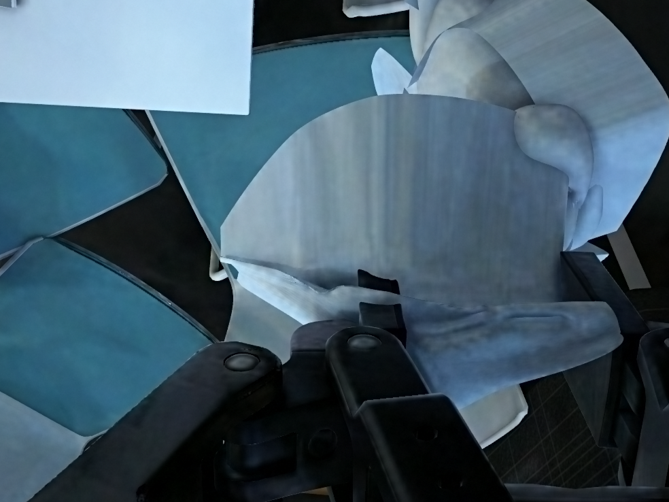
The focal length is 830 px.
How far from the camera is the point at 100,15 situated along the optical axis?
0.740m

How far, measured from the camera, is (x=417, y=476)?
9.0 cm

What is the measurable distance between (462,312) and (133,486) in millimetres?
69

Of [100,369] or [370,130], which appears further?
[100,369]

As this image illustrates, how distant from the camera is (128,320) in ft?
4.633

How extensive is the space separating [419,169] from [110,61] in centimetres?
66.8

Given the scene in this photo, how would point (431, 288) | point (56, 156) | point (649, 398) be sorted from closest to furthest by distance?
point (649, 398) < point (431, 288) < point (56, 156)

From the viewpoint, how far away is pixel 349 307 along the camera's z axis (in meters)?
0.146

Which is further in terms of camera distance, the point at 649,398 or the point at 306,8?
the point at 306,8

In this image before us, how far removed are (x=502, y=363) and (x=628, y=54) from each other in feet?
0.274

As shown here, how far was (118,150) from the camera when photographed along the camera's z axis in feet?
3.798

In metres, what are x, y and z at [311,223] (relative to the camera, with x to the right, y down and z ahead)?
(-0.005, -0.006, 0.169)

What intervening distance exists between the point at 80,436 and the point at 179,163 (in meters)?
0.749

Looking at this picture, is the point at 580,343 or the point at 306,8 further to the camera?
the point at 306,8

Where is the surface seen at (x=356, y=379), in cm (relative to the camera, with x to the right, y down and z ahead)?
(0.3, 1.8, 11.5)

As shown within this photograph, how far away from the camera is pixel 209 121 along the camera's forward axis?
113.4 centimetres

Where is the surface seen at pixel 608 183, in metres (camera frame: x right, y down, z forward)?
(0.061, -0.015, 0.187)

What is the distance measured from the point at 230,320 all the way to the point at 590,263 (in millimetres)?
1204

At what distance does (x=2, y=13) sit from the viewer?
733 mm

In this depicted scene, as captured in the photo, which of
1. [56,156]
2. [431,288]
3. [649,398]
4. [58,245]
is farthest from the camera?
[58,245]

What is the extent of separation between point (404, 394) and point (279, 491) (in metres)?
0.027

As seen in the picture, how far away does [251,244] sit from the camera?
184 mm

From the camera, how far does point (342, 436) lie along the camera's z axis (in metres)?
0.124
